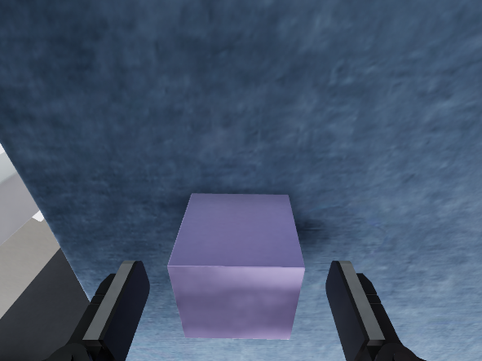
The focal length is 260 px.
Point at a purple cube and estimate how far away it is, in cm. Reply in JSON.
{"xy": [246, 283], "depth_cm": 9.7}
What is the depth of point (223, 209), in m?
0.12
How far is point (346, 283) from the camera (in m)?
0.10
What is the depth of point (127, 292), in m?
0.10
